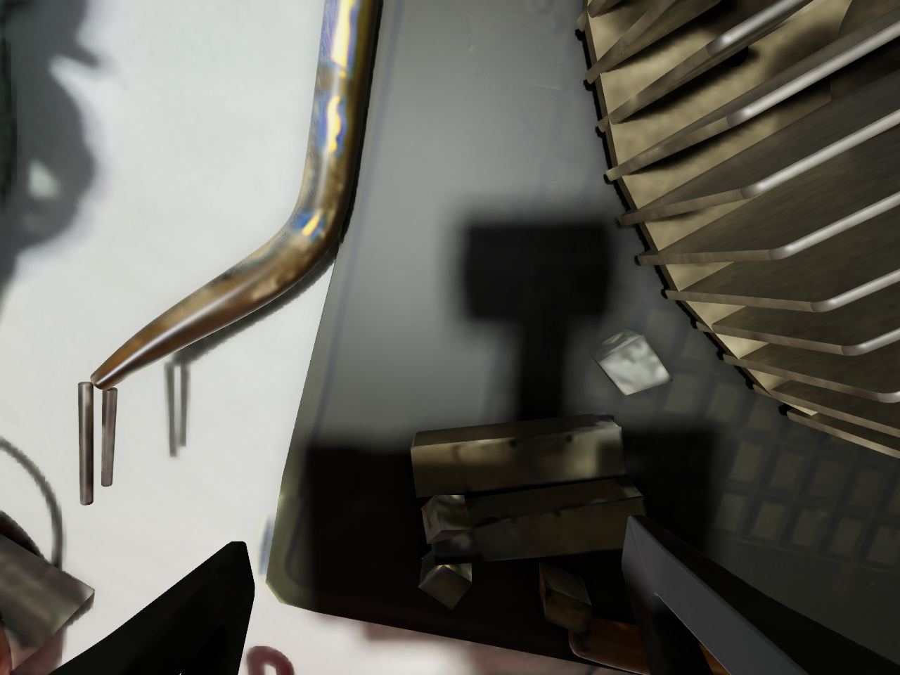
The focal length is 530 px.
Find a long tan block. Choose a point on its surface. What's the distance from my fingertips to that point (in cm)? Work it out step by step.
Where the fingertips would meet: at (438, 551), depth ≈ 11.0 cm
Long tan block: at (460, 472), depth ≈ 16.8 cm
Ahead = object depth − fingertip depth = 16.8 − 11.0 = 5.8 cm
Right of the fingertips ≈ 0.6 cm
Down from the fingertips ≈ -0.1 cm
Total distance = √(ahead² + right² + down²) = √(5.8² + 0.6² + (-0.1)²) = 5.8 cm
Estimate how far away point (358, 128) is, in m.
0.158
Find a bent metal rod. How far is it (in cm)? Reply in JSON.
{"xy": [225, 302], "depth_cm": 14.8}
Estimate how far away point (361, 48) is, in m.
0.151
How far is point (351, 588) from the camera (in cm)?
19.6
